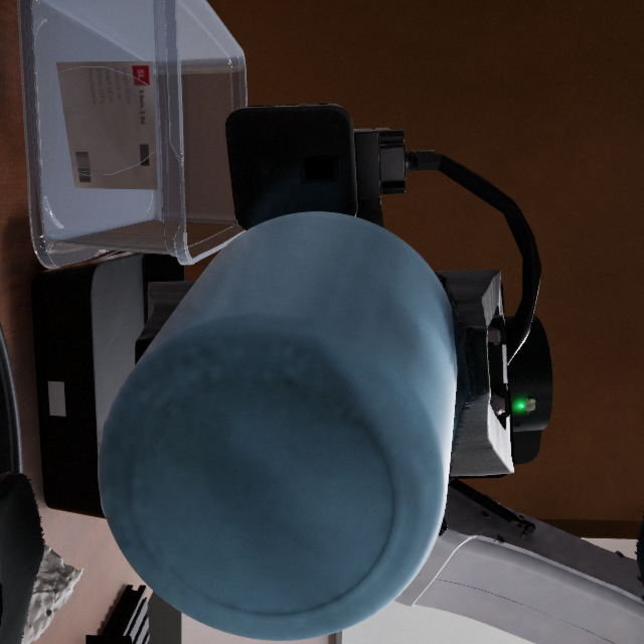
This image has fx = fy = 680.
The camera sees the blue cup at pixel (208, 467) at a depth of 0.105 metres.
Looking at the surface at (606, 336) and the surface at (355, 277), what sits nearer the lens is the surface at (355, 277).
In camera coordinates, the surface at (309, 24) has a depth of 0.887 metres.
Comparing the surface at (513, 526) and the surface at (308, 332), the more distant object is the surface at (513, 526).
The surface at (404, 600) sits 0.354 metres from the camera.
